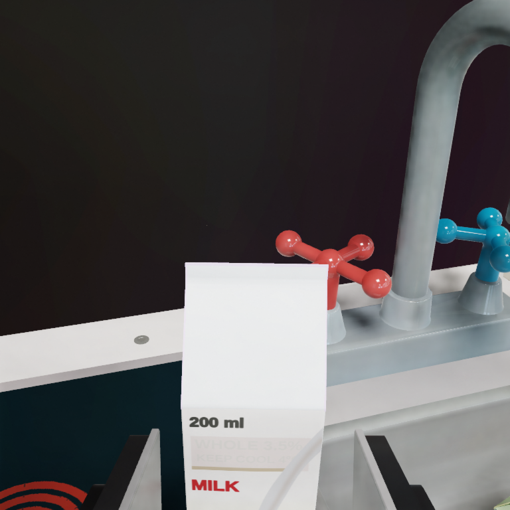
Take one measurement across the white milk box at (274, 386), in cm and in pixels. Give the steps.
Actual span ≈ 3.7 cm
Endpoints: (181, 385), (325, 388)
Span in the image = √((325 - 181)² + (388 - 385)²) = 144 px
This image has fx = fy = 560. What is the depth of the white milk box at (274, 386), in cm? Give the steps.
Distance from the camera = focal length × actual span / span in the image = 560 × 3.7 / 144 = 14.4 cm
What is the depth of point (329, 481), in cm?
23.8
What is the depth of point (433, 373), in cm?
27.0
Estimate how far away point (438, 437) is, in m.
0.25
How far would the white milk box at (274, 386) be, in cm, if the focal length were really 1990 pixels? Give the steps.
Distance from the camera = focal length × actual span / span in the image = 1990 × 3.7 / 144 = 51.1 cm
